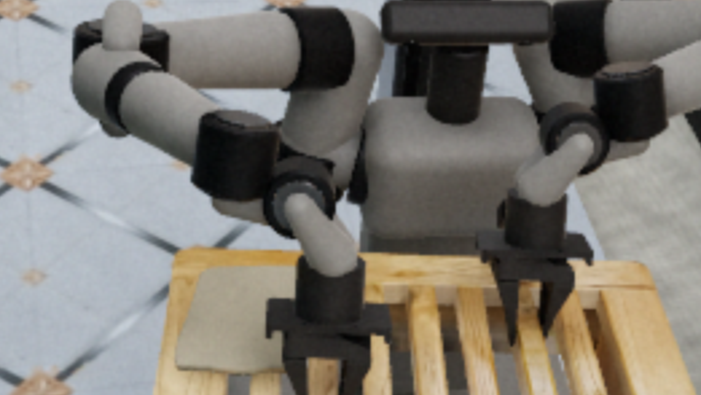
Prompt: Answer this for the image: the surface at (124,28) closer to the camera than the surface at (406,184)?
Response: yes

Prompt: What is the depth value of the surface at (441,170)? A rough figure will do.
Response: 5 feet

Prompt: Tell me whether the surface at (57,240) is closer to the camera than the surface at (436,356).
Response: no

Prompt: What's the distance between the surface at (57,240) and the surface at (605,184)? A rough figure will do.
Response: 3 feet

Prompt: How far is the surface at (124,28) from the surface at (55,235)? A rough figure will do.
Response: 4 feet

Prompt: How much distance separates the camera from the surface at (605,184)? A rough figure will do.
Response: 9 feet

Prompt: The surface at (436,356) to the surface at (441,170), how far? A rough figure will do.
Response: 1 foot

